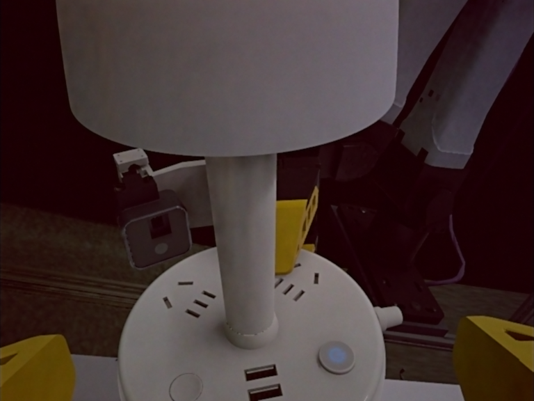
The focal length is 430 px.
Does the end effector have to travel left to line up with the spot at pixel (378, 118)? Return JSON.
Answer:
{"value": false}
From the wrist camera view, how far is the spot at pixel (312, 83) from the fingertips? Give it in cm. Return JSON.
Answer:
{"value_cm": 5.5}
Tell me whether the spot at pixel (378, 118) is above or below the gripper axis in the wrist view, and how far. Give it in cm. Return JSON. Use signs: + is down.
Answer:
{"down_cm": -4.1}
